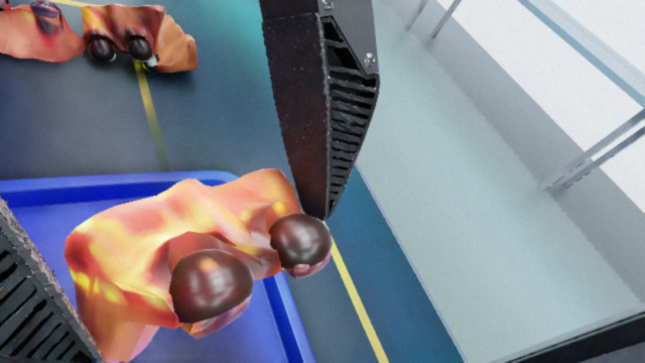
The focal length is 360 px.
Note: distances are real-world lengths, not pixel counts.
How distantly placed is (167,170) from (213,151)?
0.151ft

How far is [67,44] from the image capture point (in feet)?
1.010

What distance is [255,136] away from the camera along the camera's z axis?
357 mm

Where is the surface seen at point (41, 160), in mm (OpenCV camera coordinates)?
(-193, -14, 248)

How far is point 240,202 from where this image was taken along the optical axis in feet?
0.392

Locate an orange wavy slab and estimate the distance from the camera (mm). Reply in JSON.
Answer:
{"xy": [204, 246], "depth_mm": 91}

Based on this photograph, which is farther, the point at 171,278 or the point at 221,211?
the point at 221,211

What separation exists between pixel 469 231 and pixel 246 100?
1.595 m

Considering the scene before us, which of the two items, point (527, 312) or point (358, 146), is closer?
point (358, 146)

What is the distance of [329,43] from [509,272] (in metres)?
1.847

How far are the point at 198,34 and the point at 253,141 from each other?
17.2 centimetres

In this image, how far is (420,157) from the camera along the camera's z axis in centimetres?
196.6

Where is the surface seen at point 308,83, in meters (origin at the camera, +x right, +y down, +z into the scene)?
(-0.004, -0.030, 0.111)

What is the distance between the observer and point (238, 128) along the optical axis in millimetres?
353

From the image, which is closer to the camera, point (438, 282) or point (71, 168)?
point (71, 168)

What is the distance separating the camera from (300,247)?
3.97 inches

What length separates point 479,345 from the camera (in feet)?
4.323

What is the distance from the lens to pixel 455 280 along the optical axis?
147.6 cm
